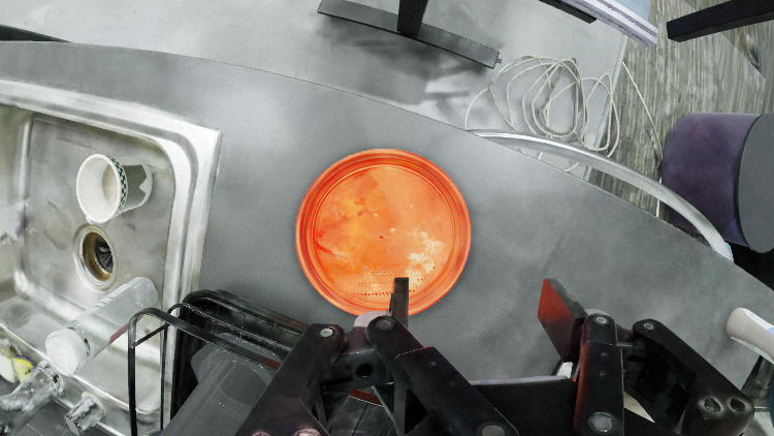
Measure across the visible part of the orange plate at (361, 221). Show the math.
Actual size ~ 16.0 cm
Opposite edges: (295, 232), (471, 232)
Apparent size = 471 - 295 = 176 px
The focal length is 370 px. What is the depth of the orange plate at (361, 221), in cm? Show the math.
Distance from the camera = focal length * actual size / apparent size = 370 * 16.0 / 176 = 33.6 cm
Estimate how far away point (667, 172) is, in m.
1.166
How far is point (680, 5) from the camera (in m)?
1.021
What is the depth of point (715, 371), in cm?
8.1
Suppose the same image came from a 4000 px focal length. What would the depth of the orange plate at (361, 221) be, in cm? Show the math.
Distance from the camera = focal length * actual size / apparent size = 4000 * 16.0 / 176 = 363.6 cm
